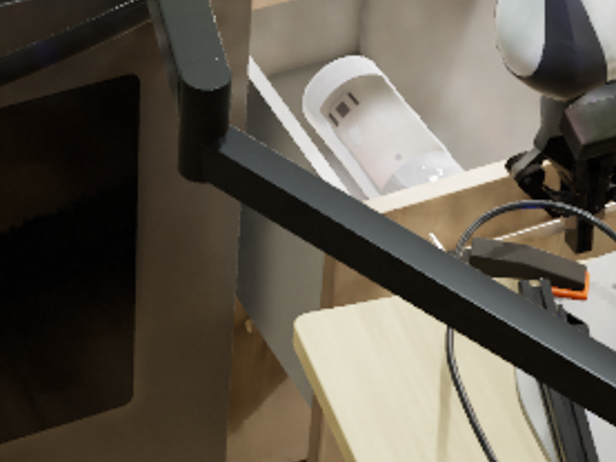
The distance of pixel column 419, row 58 from the water bottle seen at column 390, row 147 is about 0.13 metres.
The z-distance from the camera to pixel column 479, row 147 is 2.51 metres.
The camera sees the water bottle seen at column 390, row 147 at a depth of 2.48 metres.
Of pixel column 156, row 300 and pixel column 396, row 338, the camera is farther from pixel column 156, row 300.
